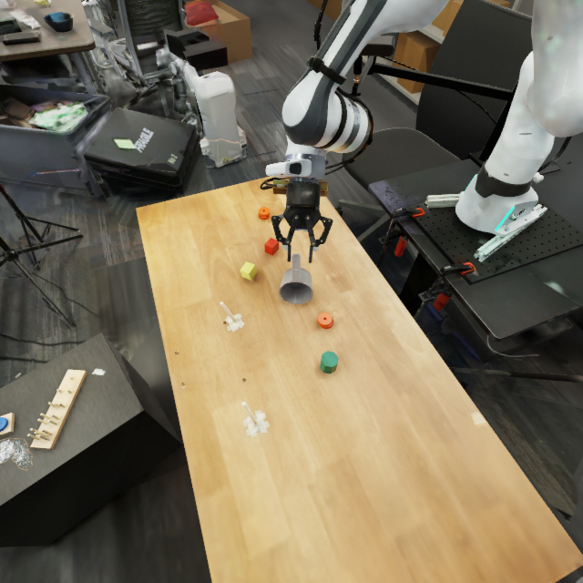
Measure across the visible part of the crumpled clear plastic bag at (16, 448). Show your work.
Physical span: about 6.5 cm
Edge pixels: (16, 438), (16, 464)
Apparent span = 464 - 438 = 26 px
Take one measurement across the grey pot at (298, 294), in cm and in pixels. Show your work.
Physical span: about 7.2 cm
Edge pixels: (282, 278), (311, 278)
Apparent span = 311 - 282 = 29 px
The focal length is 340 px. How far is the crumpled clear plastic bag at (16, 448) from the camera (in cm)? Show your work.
Distance = focal length * physical span / apparent span = 340 * 6.5 / 26 = 85.0 cm
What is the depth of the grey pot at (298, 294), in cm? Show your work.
Distance = focal length * physical span / apparent span = 340 * 7.2 / 29 = 84.4 cm
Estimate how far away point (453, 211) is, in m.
1.005
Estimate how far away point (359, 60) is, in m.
0.900
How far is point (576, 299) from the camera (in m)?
0.837
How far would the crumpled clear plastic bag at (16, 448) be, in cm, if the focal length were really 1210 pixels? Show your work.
Distance = focal length * physical span / apparent span = 1210 * 6.5 / 26 = 302.5 cm
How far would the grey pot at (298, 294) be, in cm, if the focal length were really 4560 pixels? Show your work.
Distance = focal length * physical span / apparent span = 4560 * 7.2 / 29 = 1132.1 cm
